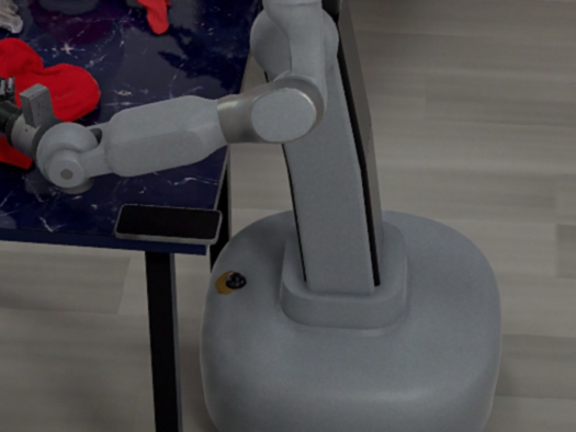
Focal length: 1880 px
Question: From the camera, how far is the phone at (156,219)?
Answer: 2.91m.

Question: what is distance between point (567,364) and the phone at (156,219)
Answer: About 1.18m, straight-line.

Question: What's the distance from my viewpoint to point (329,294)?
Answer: Somewhere near 3.40m.

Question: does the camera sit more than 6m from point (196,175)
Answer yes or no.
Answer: no

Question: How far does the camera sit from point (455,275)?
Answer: 3.56m.

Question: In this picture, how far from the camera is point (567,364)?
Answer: Somewhere near 3.76m.

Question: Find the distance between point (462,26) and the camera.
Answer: I'd estimate 4.70m.

